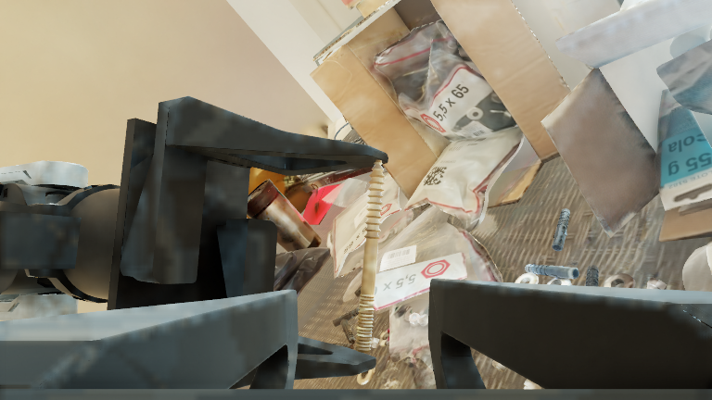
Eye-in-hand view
The white parts bag near (452, 175) is at a depth of 58 cm.
A straight line from the brass bolt near (371, 251) to the white parts bag near (452, 175) would be 45 cm long.
Along the camera's viewing axis, the brass bolt near (371, 251) is 16 cm out.
Of the spot at (417, 18) and the spot at (337, 168), the lower depth value goes to the spot at (337, 168).
